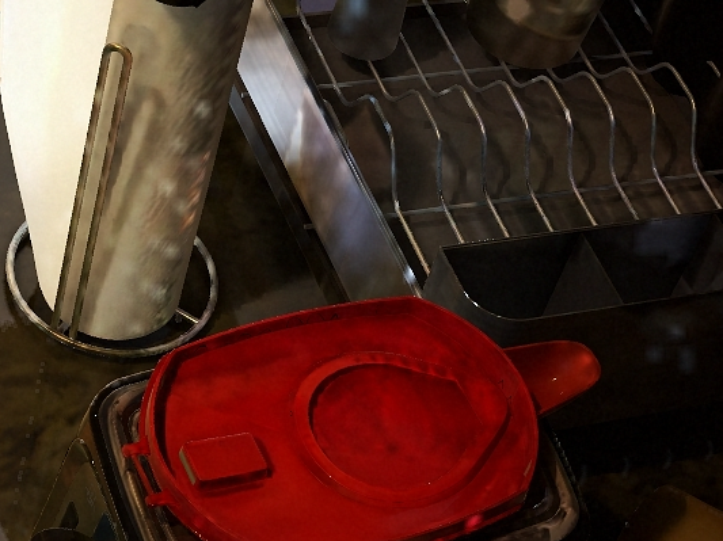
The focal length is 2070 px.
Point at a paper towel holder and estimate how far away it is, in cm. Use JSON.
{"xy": [96, 216], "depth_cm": 111.1}
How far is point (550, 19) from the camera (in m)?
1.341
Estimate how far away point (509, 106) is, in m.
1.380
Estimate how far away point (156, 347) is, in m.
1.199
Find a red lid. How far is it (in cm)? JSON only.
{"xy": [361, 381], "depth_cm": 98.0}
